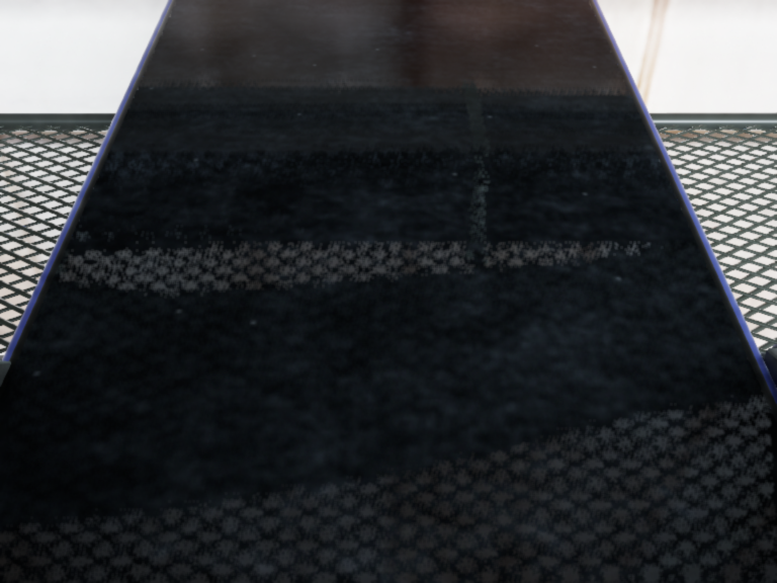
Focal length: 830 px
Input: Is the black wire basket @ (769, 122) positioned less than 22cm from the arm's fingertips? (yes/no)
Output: yes
